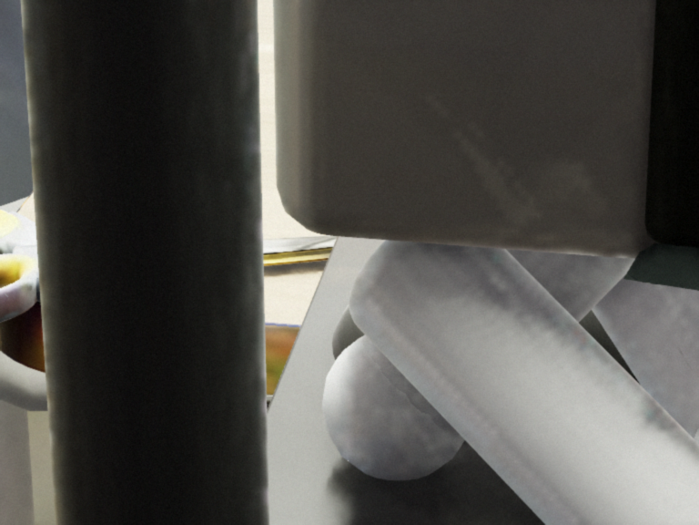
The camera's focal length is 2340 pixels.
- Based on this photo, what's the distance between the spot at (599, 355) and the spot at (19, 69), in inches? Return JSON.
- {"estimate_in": 29.6}
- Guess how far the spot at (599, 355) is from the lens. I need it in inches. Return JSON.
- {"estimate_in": 17.7}
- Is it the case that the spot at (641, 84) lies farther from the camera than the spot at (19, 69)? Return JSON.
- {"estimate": false}
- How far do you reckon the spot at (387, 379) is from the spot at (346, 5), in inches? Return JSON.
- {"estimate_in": 4.1}
